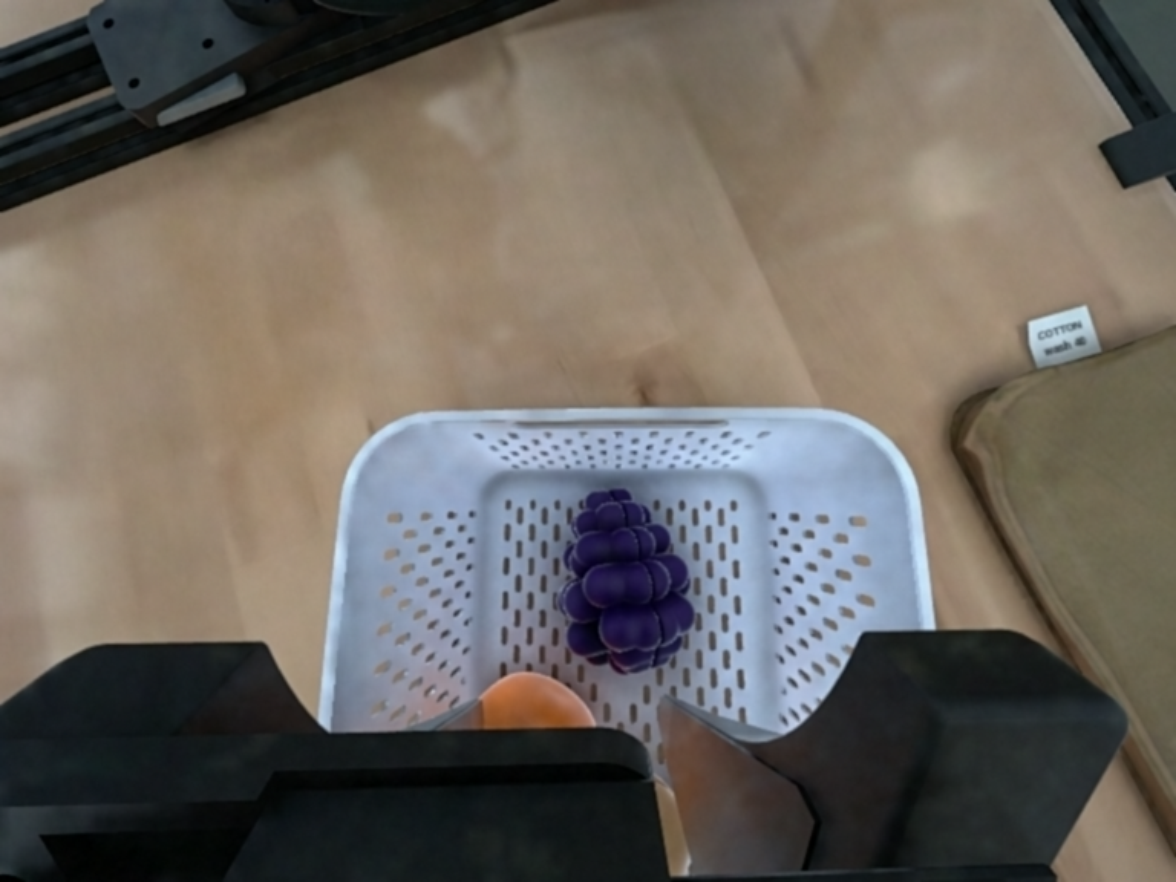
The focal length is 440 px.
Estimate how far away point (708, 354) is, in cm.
20.5
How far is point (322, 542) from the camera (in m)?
0.20
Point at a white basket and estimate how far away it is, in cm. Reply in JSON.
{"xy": [431, 461], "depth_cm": 15.0}
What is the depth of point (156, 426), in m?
0.22
